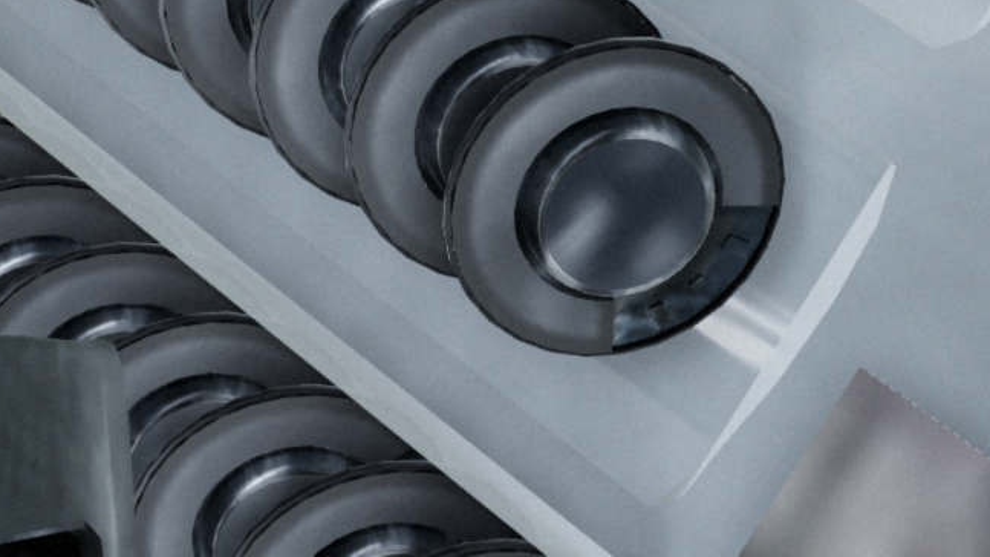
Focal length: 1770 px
How far must the end effector move forward until its tips are level with pixel (820,441)? A rough figure will do. Use a full sentence.
Answer: The forward offset of pixel (820,441) from the gripper's fingertips along the approach axis is 2in.
If the end effector travels 1.7in straight along where it's pointed, does it stop short of pixel (491,161)? (yes/no)
Answer: yes
Which way should I jog the tool to line it up with pixel (820,441), left or right? Use a full sentence.
Answer: From the hand's current position, pixel (820,441) is to the right.
Relative to my gripper, is pixel (491,161) on the left or the right? Use a full sentence.
Answer: Pixel (491,161) lies to the gripper's left.
